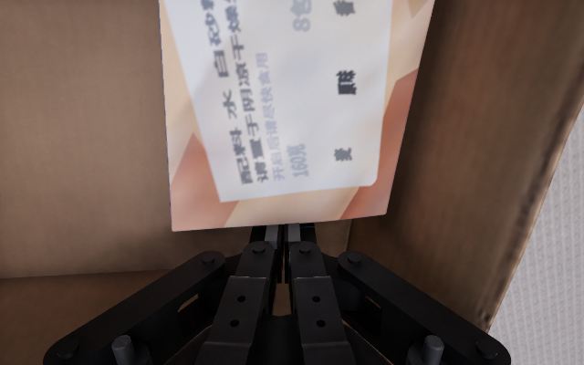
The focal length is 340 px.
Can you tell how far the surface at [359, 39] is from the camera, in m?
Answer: 0.123 m, roughly.
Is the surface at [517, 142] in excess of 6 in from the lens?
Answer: no
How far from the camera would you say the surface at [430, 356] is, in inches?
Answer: Looks like 3.7 in.
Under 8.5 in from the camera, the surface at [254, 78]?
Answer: yes
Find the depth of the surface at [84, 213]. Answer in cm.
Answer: 19.2 cm or so.
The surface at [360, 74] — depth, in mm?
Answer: Roughly 129 mm from the viewpoint.
